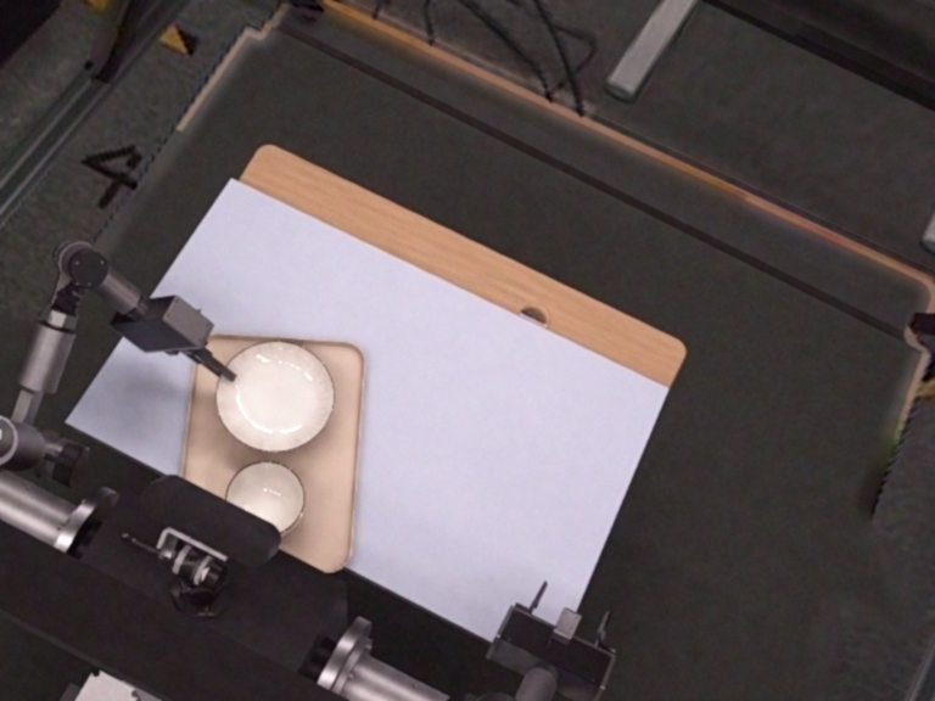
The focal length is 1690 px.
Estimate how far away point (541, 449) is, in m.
2.617
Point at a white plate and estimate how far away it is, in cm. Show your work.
Location: (296, 404)
Edges: (215, 396), (334, 396)
Size in the image = 334 - 215 = 119 px
Physical size ≈ 18.0 cm
Distance from the camera = focal length * physical size / size in the image = 1690 * 18.0 / 119 = 255.6 cm
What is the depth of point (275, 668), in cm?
105.4
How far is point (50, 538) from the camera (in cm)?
201.9
